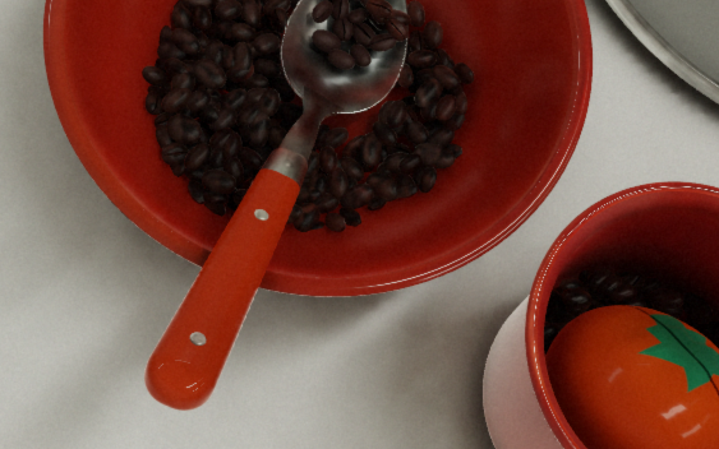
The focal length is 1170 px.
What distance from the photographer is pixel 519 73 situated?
0.38 m

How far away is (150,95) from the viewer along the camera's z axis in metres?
0.38

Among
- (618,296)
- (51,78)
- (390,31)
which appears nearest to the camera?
(51,78)

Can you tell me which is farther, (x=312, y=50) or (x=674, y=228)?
(x=312, y=50)

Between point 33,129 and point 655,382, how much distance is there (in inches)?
8.45

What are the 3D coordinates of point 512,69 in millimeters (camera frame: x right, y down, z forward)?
(50, -51, 385)

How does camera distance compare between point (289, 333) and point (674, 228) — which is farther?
point (289, 333)

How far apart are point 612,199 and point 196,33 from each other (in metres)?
0.15

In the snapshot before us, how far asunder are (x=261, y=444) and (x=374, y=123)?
0.11m

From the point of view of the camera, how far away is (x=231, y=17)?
1.278 feet

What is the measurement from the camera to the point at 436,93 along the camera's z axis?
1.280 ft

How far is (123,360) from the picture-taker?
0.37m

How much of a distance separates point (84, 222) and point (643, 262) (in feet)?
0.58

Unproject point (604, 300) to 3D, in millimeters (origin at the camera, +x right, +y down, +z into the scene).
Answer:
(79, 24, 375)

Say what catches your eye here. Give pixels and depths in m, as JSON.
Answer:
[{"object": "spoon", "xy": [174, 365], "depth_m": 0.276}, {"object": "coffee bean", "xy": [354, 195], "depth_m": 0.382}]

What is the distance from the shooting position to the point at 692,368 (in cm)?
31.2

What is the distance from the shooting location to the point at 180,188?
14.57 inches

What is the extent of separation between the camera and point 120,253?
37.8 centimetres
